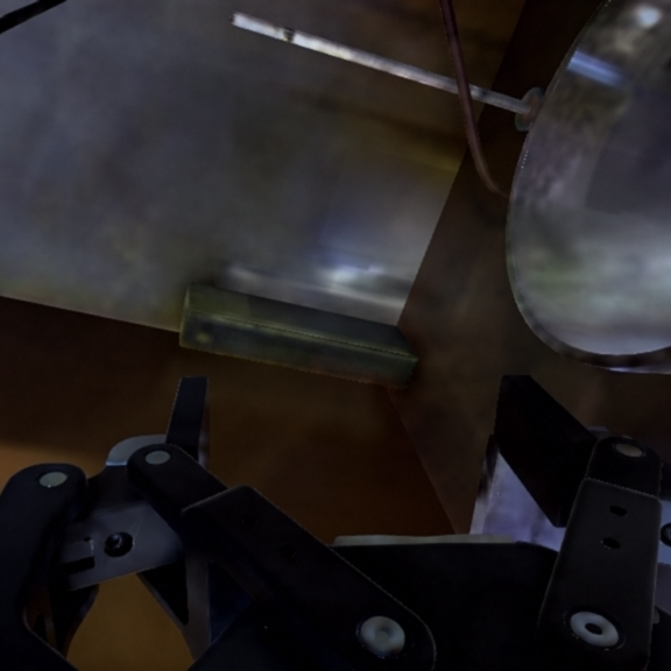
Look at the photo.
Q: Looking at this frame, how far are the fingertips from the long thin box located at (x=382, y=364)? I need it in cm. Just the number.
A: 15.7
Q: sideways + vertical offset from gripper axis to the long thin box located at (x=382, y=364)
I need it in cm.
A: 4.4 to the right and 5.3 down
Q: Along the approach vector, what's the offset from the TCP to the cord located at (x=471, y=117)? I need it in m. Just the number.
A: 0.077
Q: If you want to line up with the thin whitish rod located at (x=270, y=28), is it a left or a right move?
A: left
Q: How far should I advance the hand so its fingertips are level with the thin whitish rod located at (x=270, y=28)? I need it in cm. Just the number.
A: 11.2
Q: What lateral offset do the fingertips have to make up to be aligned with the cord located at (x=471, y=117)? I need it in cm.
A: 5.4 to the right
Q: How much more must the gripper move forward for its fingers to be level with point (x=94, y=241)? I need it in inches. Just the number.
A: 6.8
